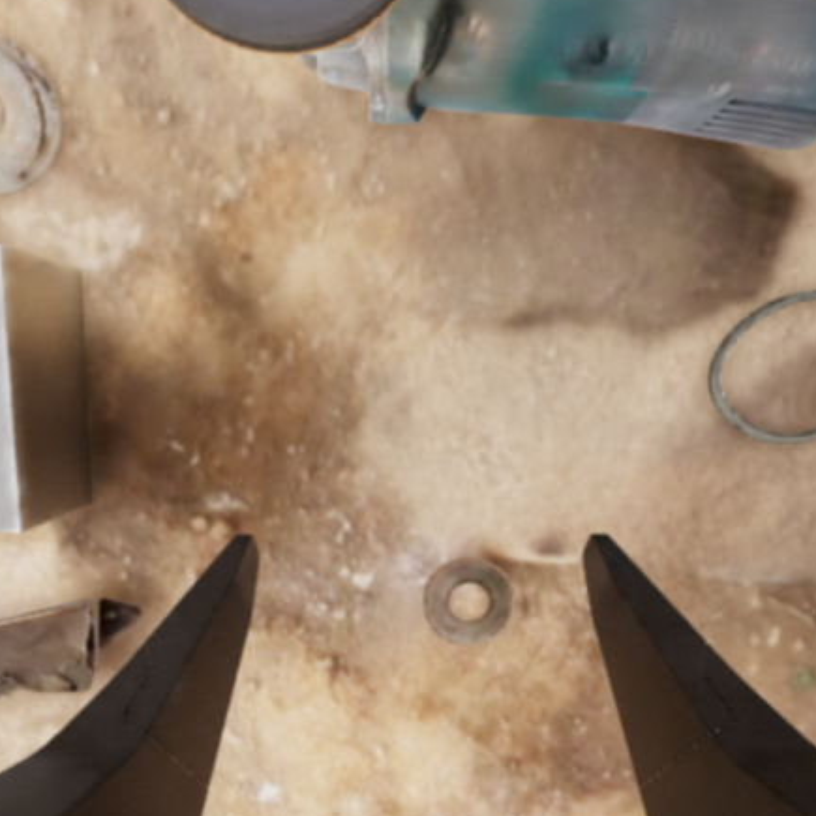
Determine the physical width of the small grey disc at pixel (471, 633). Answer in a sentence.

I'd estimate 5.5 cm.

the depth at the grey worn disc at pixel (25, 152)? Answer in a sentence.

It's roughly 25.8 cm from the lens.

